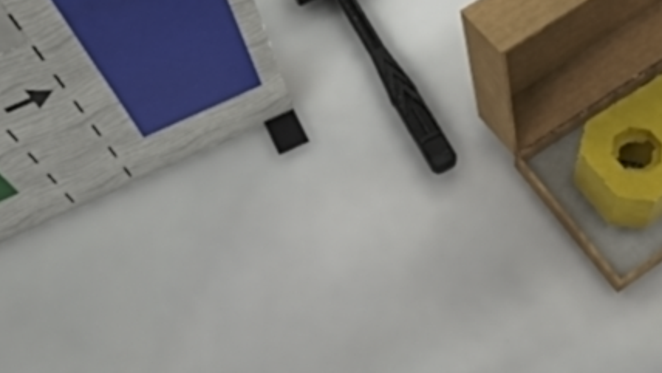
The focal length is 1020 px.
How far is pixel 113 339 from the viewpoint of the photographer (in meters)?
0.719

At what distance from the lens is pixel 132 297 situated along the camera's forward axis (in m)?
0.730

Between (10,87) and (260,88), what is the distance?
0.580ft

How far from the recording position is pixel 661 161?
2.147 feet

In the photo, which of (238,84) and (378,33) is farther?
(378,33)

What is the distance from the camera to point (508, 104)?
2.170 ft

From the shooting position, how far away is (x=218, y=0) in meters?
0.633

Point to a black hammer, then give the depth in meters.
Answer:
(406, 99), 0.743 meters

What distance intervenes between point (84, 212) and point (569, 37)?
1.233 feet

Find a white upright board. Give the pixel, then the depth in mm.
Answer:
(47, 61), 617 mm

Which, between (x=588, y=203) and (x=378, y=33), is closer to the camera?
(x=588, y=203)

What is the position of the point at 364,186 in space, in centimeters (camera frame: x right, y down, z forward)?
(2.5, 0.0, 74.0)

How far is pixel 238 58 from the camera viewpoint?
690mm

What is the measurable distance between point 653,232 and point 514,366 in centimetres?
13.4

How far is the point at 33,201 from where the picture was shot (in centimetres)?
73.5

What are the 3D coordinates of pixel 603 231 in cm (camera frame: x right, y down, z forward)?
(18.9, 3.1, 69.3)

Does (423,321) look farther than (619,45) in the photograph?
No

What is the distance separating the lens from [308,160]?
2.478ft

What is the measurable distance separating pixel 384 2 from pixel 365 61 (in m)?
0.056

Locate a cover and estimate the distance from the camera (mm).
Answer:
(594, 197), 681 mm
